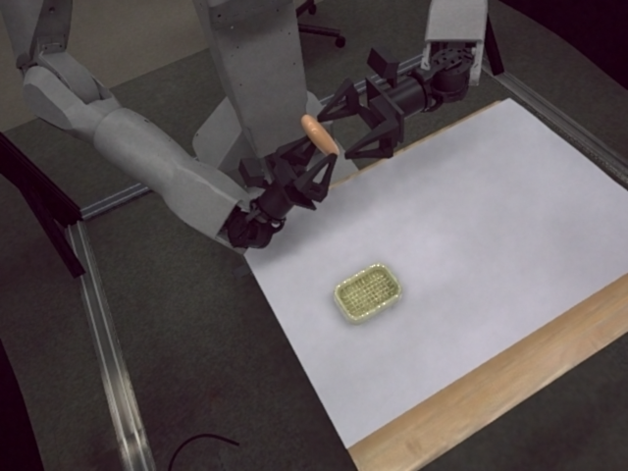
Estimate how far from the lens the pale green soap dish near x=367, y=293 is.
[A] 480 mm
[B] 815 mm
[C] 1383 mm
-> B
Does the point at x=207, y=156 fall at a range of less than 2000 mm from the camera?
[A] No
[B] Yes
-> B
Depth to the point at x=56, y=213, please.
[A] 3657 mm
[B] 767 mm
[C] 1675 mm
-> C
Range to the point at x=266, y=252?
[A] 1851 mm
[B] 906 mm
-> B
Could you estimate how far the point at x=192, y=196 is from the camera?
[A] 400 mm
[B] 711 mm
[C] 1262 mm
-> B
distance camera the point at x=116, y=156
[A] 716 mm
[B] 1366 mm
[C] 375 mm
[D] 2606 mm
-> A
